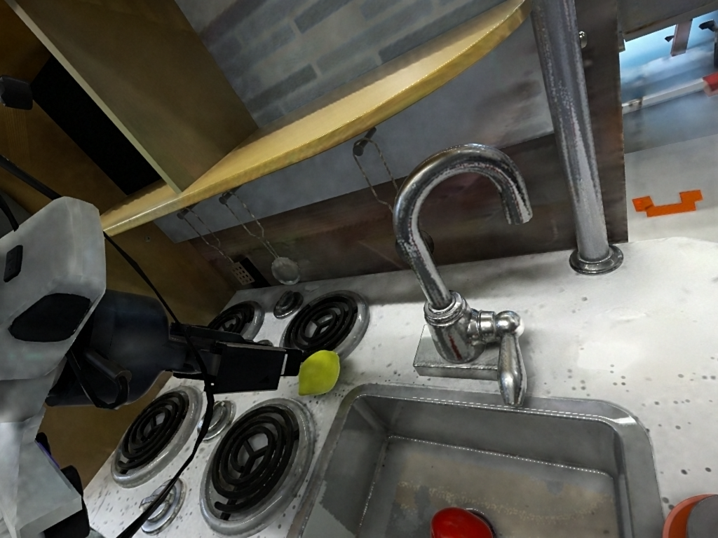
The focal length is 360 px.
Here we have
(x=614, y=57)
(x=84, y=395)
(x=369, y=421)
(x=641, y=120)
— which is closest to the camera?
(x=84, y=395)

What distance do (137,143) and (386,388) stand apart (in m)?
0.307

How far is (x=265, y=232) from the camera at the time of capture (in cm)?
54.3

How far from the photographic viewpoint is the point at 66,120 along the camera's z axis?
481 millimetres

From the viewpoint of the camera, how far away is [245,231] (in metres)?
0.559

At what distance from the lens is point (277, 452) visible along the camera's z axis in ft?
1.128

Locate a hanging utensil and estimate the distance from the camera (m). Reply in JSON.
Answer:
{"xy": [287, 265], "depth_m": 0.488}

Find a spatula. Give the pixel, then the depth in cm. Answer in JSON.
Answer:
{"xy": [231, 267], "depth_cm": 53.2}

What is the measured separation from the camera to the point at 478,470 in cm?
33.0

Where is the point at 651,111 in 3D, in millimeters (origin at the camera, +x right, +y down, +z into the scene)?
(1179, -634, 1440)

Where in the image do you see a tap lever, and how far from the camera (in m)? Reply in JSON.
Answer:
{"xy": [515, 393], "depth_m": 0.267}

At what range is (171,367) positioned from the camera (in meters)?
0.234

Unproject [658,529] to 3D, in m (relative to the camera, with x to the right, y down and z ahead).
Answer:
(0.168, 0.147, 0.201)

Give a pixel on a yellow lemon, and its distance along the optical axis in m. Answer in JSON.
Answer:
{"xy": [313, 383], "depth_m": 0.378}

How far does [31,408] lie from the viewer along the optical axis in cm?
18.4

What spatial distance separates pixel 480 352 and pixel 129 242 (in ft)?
1.744

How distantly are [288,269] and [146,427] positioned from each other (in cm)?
29.6

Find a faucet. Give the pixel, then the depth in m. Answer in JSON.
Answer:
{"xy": [451, 160], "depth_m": 0.231}

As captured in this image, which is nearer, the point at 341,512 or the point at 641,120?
the point at 341,512

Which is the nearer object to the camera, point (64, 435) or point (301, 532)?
point (301, 532)

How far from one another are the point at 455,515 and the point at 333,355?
18.2 cm

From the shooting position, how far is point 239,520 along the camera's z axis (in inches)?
12.50
